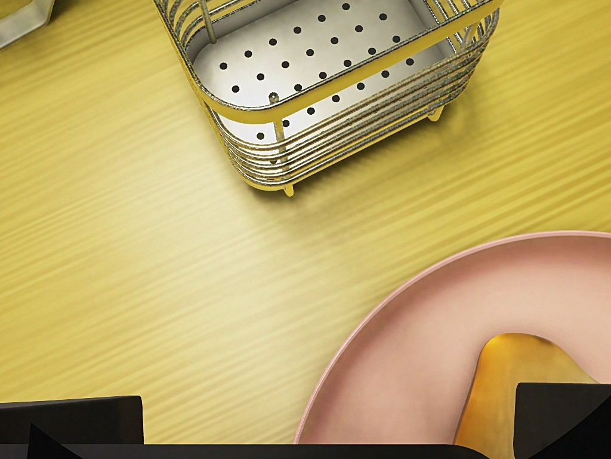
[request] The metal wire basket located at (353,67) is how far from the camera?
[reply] 18.7 centimeters
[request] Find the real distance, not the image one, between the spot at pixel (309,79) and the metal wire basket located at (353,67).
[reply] 9.8 centimeters
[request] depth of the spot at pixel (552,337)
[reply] 26.8 centimeters
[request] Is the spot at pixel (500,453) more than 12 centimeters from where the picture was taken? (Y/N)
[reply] Y
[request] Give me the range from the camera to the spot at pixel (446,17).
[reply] 26.7 centimeters
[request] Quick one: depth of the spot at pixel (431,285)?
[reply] 25.7 centimeters
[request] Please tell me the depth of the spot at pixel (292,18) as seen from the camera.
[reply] 28.9 centimeters
